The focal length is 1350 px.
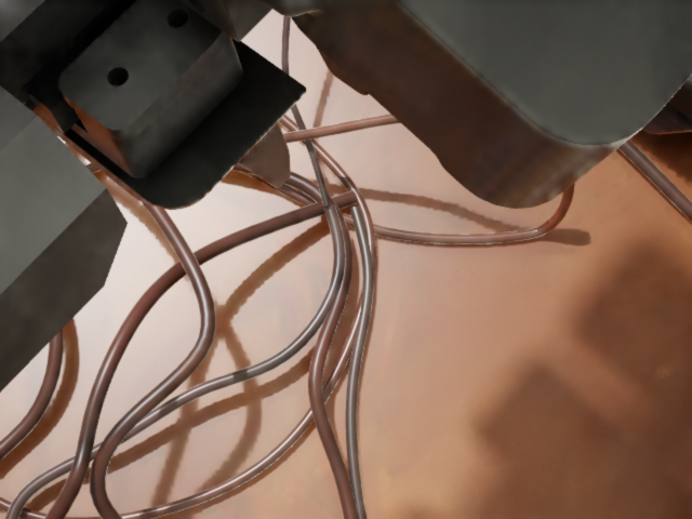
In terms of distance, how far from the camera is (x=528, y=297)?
400 millimetres

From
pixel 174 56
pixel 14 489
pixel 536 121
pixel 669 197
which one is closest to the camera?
pixel 536 121

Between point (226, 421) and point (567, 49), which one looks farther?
point (226, 421)

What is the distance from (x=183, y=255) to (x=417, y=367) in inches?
3.06

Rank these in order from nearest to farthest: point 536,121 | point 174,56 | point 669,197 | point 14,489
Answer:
point 536,121 < point 174,56 < point 14,489 < point 669,197

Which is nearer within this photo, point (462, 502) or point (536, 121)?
point (536, 121)

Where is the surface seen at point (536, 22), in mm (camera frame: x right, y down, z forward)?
(21, -26, 148)

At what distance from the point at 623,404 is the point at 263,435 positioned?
0.343 feet

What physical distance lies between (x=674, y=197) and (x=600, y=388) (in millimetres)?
63

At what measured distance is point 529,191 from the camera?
0.167 meters

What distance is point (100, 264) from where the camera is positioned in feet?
0.609

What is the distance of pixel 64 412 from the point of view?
38.7 cm

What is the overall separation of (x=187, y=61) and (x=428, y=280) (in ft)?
0.727

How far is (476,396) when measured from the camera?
39.2 cm

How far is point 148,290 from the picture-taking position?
362 mm

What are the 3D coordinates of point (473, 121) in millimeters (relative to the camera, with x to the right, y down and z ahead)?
(15, -16, 157)

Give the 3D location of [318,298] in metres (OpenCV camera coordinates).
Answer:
(-0.008, 0.012, 0.398)

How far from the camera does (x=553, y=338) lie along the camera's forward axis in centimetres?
39.7

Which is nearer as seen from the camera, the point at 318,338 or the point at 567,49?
the point at 567,49

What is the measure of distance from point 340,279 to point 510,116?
24.3cm

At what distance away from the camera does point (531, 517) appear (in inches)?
15.06

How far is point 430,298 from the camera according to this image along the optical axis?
39.9 cm

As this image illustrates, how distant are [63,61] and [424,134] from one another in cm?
5.8
